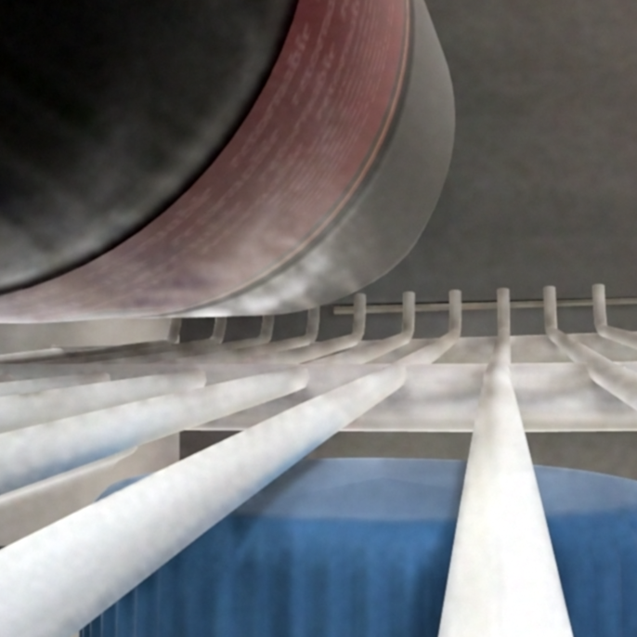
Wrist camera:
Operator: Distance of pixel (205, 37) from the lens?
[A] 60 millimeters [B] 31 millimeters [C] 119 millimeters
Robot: [C] 119 millimeters
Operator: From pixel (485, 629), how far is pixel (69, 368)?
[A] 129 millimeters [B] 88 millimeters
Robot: [A] 129 millimeters
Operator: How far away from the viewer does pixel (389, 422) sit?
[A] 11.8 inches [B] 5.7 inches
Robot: [B] 5.7 inches
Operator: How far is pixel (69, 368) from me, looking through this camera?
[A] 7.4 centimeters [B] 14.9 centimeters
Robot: [B] 14.9 centimeters
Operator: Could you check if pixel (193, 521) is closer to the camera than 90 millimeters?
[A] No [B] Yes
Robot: [B] Yes
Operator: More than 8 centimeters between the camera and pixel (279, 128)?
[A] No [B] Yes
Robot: [B] Yes
